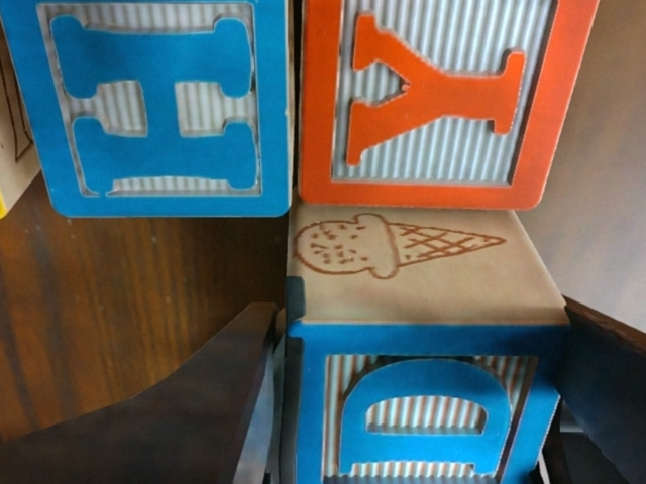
> Quick one: how much further out is point 37,397 than point 55,1? In centimetres, please. No need to be exact.
8
> What depth would a depth sensor at the camera report for point 516,109? In centimetres, please. No need to be exact.
7
> how far away is point 265,91 from the camera in this shot
In centimetres, please. No need to be exact.
7
> Work out how far point 565,331 is from the camera's viewpoint. In centimetres, please. No need to be exact.
6
